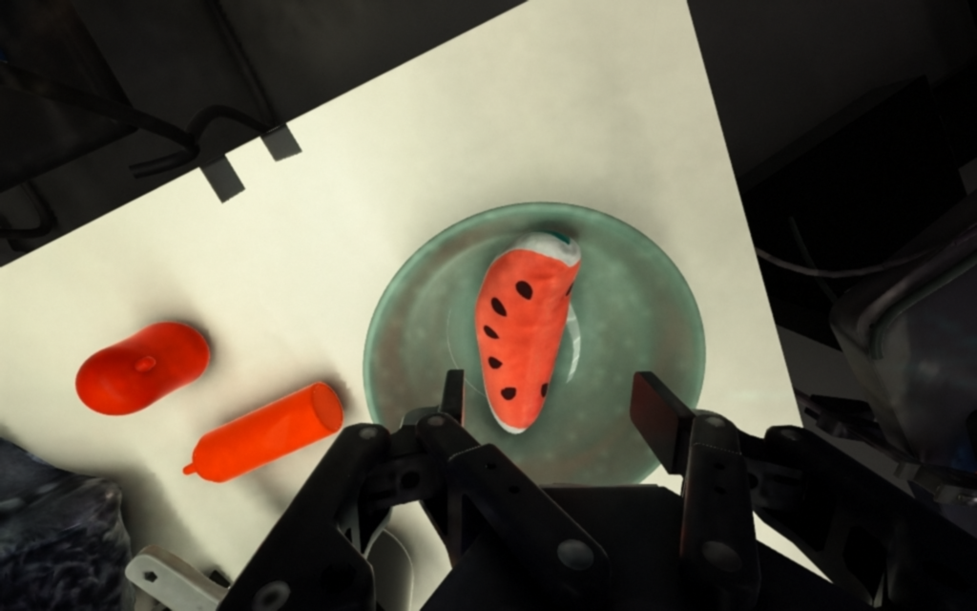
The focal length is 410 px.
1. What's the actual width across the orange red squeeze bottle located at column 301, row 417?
35 mm.
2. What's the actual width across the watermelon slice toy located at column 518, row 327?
51 mm.
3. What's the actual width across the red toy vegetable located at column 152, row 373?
41 mm.
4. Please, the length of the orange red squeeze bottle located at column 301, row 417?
116 mm.
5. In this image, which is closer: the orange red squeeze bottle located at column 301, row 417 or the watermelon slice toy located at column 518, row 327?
The watermelon slice toy.
